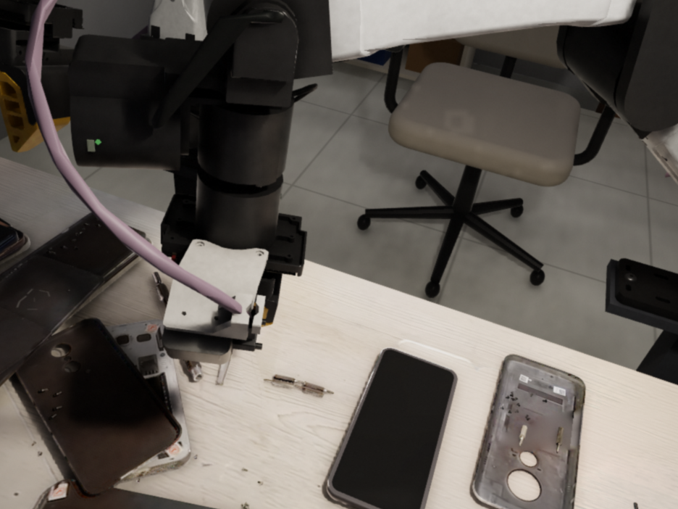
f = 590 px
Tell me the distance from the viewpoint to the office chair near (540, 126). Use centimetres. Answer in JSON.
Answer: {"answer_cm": 153.7}
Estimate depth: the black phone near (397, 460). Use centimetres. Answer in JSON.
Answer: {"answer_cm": 44.3}
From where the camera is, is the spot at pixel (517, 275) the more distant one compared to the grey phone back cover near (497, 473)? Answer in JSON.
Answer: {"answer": true}
